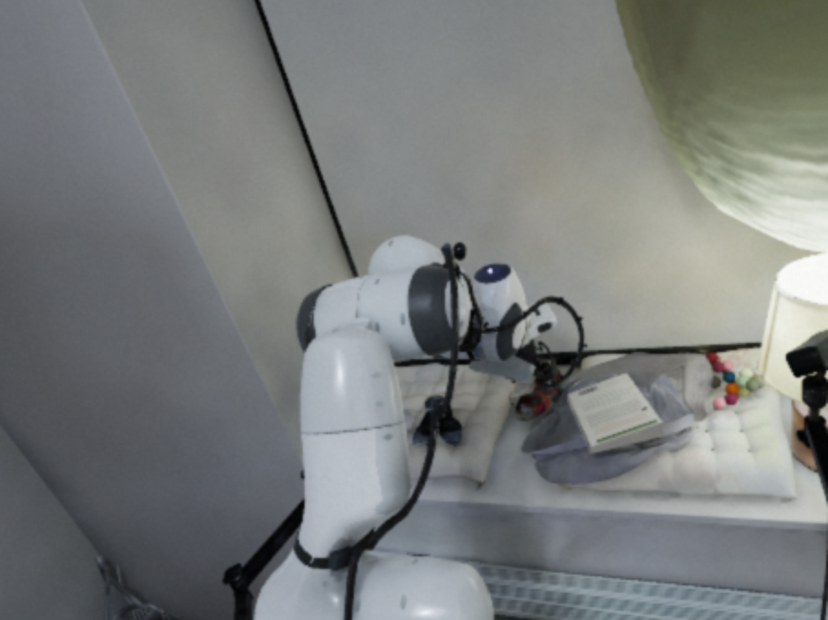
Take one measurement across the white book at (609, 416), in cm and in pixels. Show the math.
Actual size ~ 14.0 cm
Opposite edges: (580, 427), (648, 403)
Size in pixels = sqrt((648 - 580)**2 + (427 - 403)**2) = 72 px
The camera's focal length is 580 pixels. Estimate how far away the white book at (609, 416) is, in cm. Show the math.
Depth = focal length * actual size / size in pixels = 580 * 14.0 / 72 = 112.8 cm
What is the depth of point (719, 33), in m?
0.773
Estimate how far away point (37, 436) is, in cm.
166.8
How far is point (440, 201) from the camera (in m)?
1.387
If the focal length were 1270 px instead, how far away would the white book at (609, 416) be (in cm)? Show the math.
Depth = focal length * actual size / size in pixels = 1270 * 14.0 / 72 = 246.9 cm
